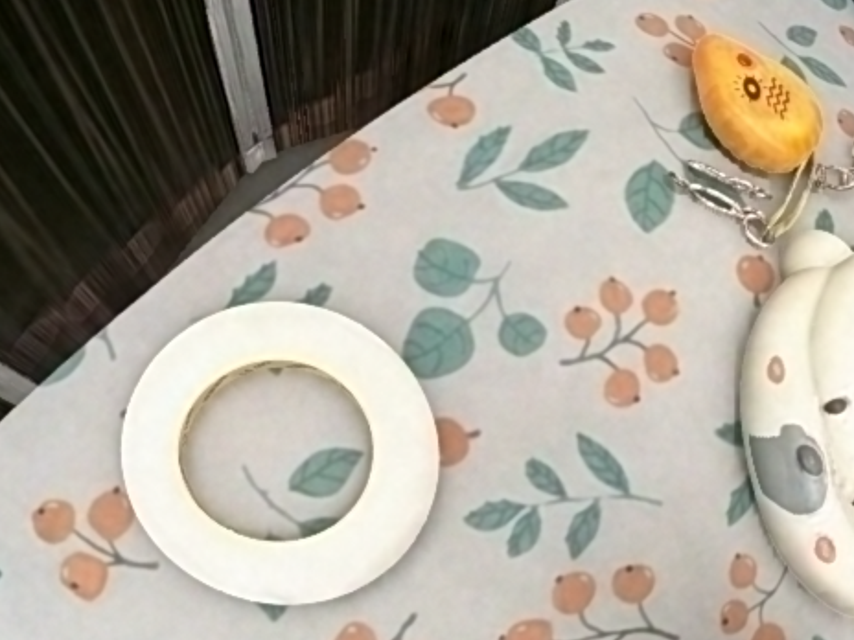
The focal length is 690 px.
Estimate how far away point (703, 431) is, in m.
0.307
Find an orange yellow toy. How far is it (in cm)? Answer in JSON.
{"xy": [768, 111], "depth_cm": 31.2}
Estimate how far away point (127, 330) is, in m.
0.301
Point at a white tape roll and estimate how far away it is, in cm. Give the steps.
Position in the image: (203, 368)
Opposite edges: (169, 342), (391, 564)
Apparent size = sqrt((391 - 169)^2 + (564 - 342)^2) = 314 px
True size ≈ 13.5 cm
Distance from the camera = focal length * true size / apparent size = 690 * 13.5 / 314 = 29.7 cm
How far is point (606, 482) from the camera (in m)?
0.299
